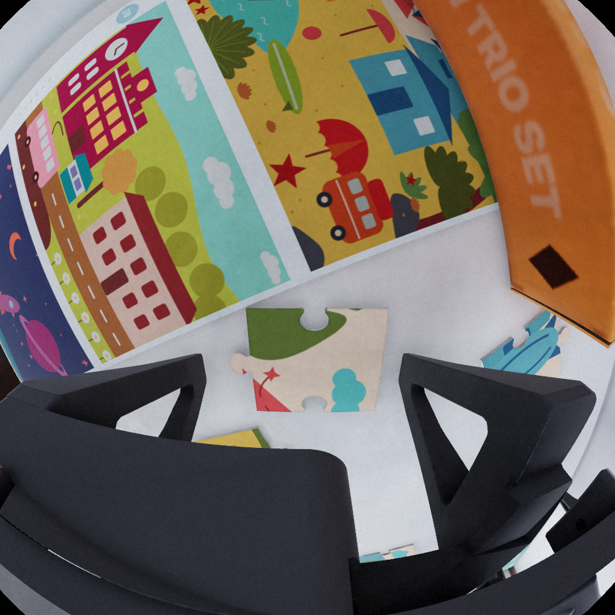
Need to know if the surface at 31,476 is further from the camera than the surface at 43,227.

no

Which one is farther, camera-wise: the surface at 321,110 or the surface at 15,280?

the surface at 15,280

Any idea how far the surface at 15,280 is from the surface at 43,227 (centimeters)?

approximately 5.0 centimetres

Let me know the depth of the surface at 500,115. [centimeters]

approximately 7.0 centimetres

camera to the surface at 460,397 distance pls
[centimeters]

approximately 6.8 centimetres

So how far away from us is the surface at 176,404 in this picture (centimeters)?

approximately 9.6 centimetres

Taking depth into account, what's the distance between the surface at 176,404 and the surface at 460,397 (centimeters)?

approximately 9.6 centimetres

